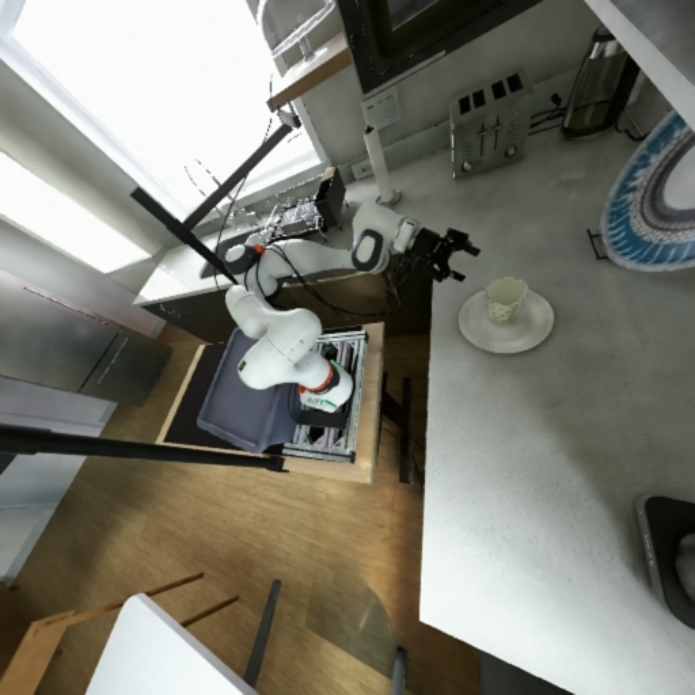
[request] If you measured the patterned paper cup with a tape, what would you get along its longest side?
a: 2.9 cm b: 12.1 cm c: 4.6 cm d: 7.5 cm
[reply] b: 12.1 cm
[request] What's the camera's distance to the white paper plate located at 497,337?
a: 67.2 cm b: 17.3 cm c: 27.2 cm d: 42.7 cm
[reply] a: 67.2 cm
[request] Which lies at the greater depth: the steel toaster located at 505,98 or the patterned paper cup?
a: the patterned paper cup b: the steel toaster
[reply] b: the steel toaster
